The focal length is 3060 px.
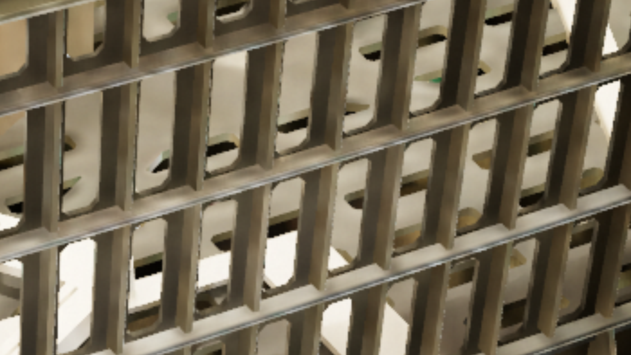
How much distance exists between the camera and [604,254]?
0.78 meters

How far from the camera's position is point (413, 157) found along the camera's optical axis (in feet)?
2.79

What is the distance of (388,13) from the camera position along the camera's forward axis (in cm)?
68.6

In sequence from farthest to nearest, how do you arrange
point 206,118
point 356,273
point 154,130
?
1. point 154,130
2. point 356,273
3. point 206,118

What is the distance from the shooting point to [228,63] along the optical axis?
34.81 inches

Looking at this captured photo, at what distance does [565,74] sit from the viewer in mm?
727

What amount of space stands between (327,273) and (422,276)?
3.5 centimetres

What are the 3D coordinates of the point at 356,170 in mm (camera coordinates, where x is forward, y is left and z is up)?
(845, -11, 2)

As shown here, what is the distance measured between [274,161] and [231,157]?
15.5 cm

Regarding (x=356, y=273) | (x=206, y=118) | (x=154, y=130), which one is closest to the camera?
(x=206, y=118)

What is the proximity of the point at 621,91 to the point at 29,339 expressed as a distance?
0.527 feet

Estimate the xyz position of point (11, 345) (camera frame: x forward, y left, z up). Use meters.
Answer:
(0.754, 0.075, -0.041)

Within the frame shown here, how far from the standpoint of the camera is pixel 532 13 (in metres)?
0.71

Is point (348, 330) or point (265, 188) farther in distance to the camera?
point (348, 330)

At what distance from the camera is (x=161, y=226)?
0.82 m

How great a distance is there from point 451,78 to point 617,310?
0.11 meters

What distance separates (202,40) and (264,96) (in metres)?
0.03

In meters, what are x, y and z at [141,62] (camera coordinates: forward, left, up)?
(0.653, 0.037, 0.025)

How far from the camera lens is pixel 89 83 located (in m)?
0.65

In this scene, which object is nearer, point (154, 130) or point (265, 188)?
point (265, 188)

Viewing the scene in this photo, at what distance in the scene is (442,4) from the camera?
3.005 ft

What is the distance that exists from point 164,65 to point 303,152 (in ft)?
0.18

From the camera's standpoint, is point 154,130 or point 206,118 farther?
point 154,130
